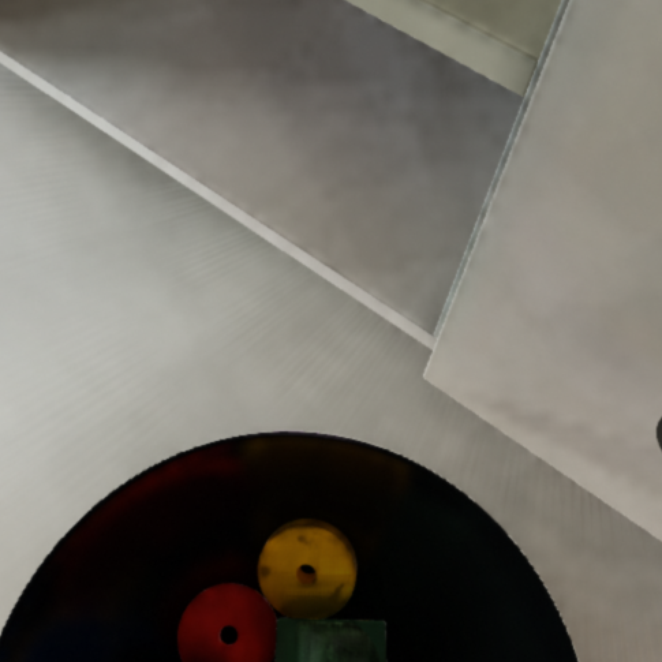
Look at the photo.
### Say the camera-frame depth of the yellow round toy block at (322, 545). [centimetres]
24.4

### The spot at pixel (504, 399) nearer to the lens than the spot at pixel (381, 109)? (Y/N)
Y

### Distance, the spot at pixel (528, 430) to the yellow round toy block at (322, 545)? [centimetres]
8.5

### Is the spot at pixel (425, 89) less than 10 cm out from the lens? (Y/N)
N

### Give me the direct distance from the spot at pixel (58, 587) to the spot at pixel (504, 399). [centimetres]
15.1

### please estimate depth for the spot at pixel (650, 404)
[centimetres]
16.5

